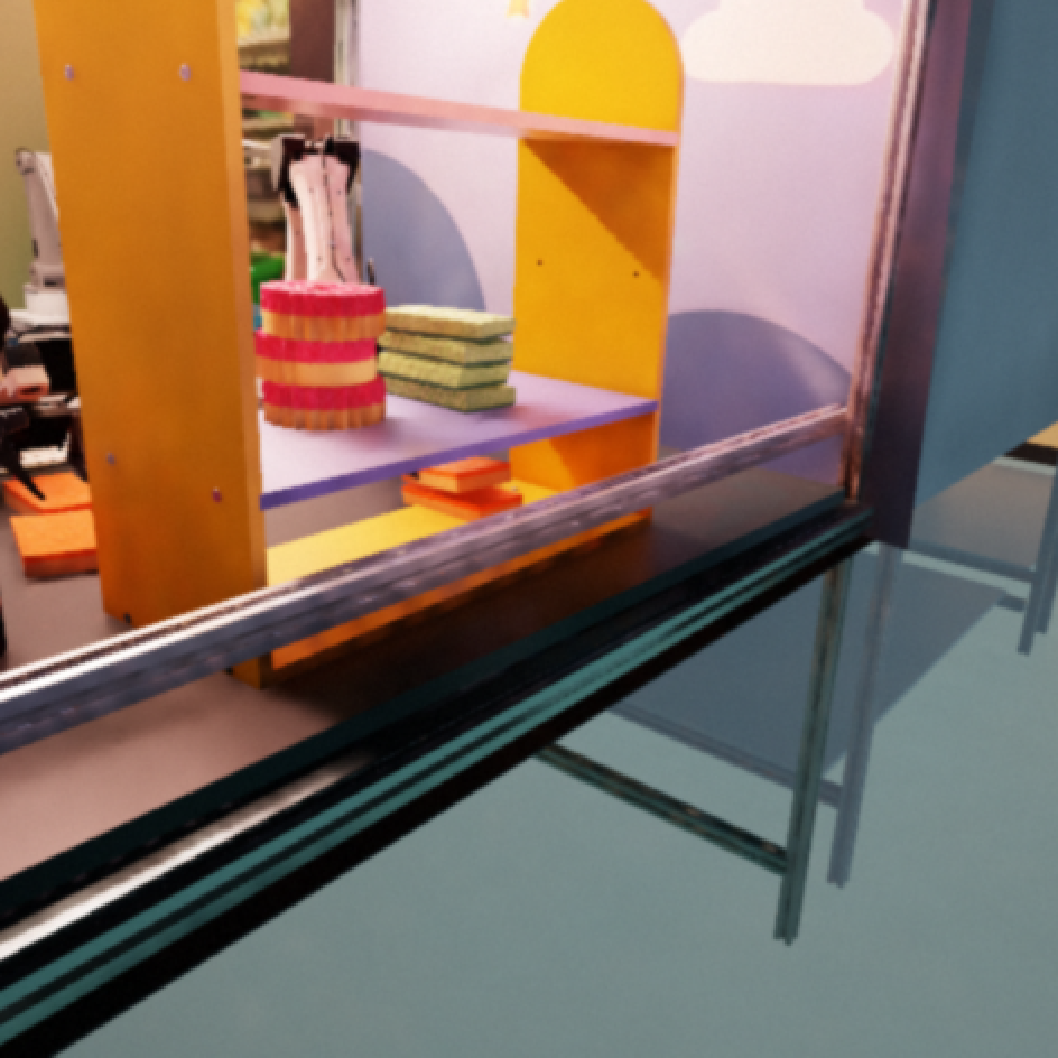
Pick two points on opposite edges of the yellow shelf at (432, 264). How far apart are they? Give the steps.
True size ≈ 55.1 cm
Opposite edges: (70, 307), (674, 237)
Size in pixels = √((674 − 70)² + (307 − 237)²) = 608 px
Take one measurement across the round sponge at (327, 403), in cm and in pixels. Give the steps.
True size ≈ 10.0 cm
Opposite edges: (264, 408), (385, 400)
Size in pixels = √((385 − 264)² + (408 − 400)²) = 121 px
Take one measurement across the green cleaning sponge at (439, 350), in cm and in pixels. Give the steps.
True size ≈ 13.2 cm
Opposite edges: (379, 346), (513, 355)
Size in pixels = √((513 − 379)² + (355 − 346)²) = 134 px
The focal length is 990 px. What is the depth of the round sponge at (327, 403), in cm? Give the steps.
Depth = focal length × true size ÷ size in pixels = 990 × 10.0 ÷ 121 = 81.8 cm
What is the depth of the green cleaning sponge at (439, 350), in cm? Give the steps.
Depth = focal length × true size ÷ size in pixels = 990 × 13.2 ÷ 134 = 97.5 cm
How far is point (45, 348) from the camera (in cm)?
113.0
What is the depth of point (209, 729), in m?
0.65
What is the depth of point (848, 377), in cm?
133.0
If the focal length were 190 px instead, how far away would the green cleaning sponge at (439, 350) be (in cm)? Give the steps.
Depth = focal length × true size ÷ size in pixels = 190 × 13.2 ÷ 134 = 18.7 cm
